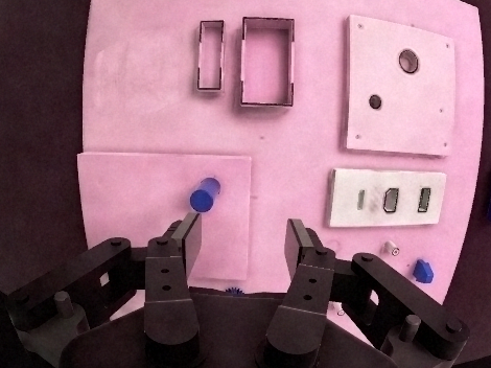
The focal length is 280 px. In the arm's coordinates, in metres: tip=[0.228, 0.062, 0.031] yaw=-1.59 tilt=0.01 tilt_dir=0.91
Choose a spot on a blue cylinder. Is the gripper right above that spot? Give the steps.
Blue cylinder: pixel (199, 200)
Spot straight below the gripper: (246, 201)
Offset right in the image ≈ -0.030 m
Offset up in the image ≈ 0.009 m
Image right, in the arm's axes = (cos(yaw), sin(yaw)) = (cos(-1.59), sin(-1.59)) = (-0.019, -1.000)
Image up, in the arm's axes = (-sin(yaw), cos(yaw)) = (1.000, -0.019)
Move = offset right × image right + offset up × image up = -0.030 × (-0.019, -1.000) + 0.009 × (1.000, -0.019) = (0.010, 0.030) m
New position = tip + move = (0.228, 0.062) + (0.010, 0.030) = (0.238, 0.092) m
Distance to move = √(0.010² + 0.030²) = 0.032 m
Lined up (within 0.02 m)? 0.032 ≥ 0.02, so no
